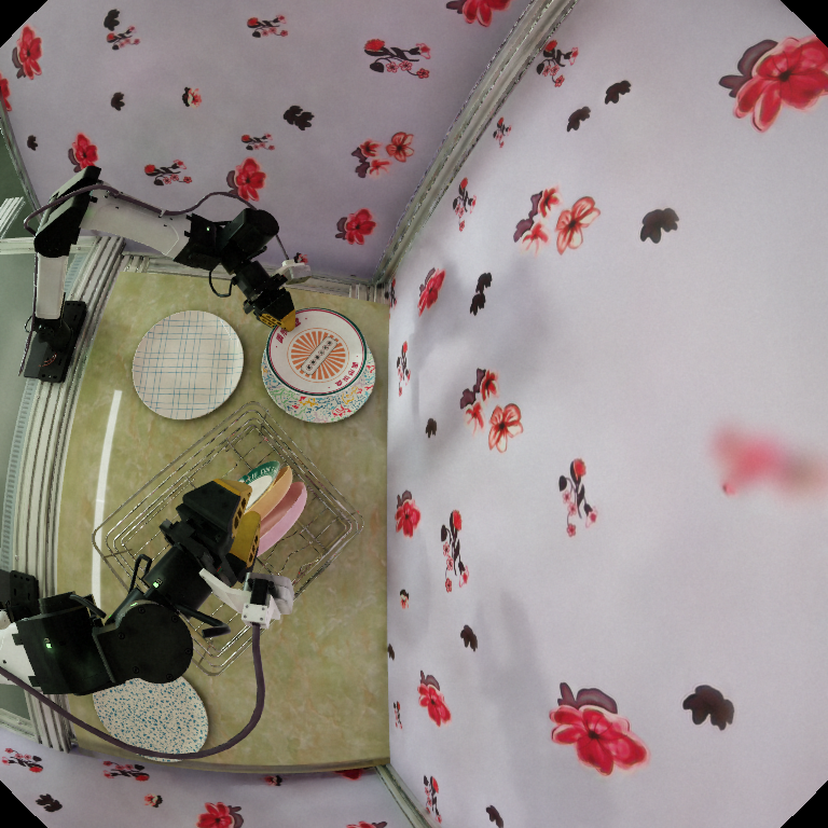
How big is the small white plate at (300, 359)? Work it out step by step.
Actual size ≈ 18.0 cm
Opposite edges: (266, 352), (367, 352)
Size in pixels = 367 - 266 = 101 px
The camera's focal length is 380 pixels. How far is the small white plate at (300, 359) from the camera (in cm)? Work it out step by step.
Distance from the camera = focal length · actual size / size in pixels = 380 · 18.0 / 101 = 67.7 cm
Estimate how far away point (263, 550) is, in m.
0.495
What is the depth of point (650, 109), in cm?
22.3
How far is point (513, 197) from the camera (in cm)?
44.6
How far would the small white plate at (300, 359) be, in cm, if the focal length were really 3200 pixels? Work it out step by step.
Distance from the camera = focal length · actual size / size in pixels = 3200 · 18.0 / 101 = 570.3 cm
